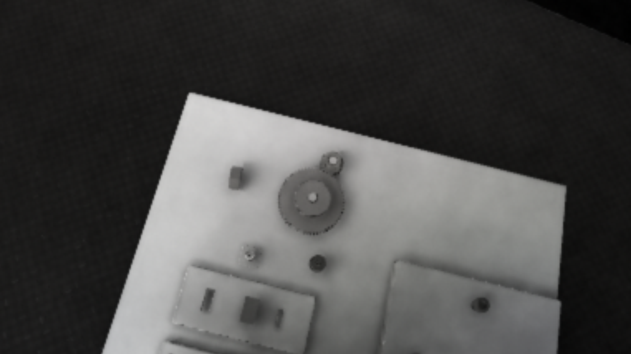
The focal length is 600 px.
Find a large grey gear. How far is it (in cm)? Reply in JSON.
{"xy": [307, 222], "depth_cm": 54.7}
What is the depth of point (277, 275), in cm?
53.9
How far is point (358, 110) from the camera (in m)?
0.608
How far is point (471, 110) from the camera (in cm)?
61.6
